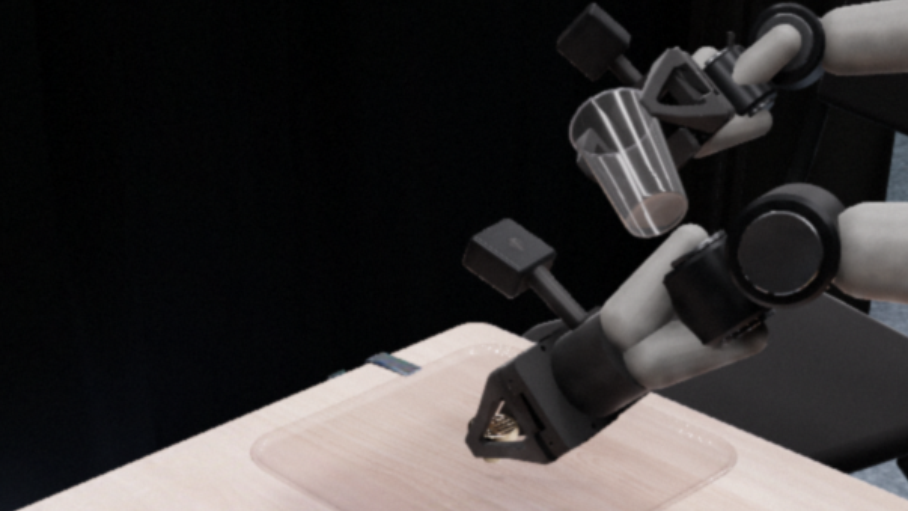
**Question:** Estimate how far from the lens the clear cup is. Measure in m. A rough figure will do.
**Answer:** 1.2 m

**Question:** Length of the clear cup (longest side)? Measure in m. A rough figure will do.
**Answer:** 0.1 m

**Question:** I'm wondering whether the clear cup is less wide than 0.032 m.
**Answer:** nope

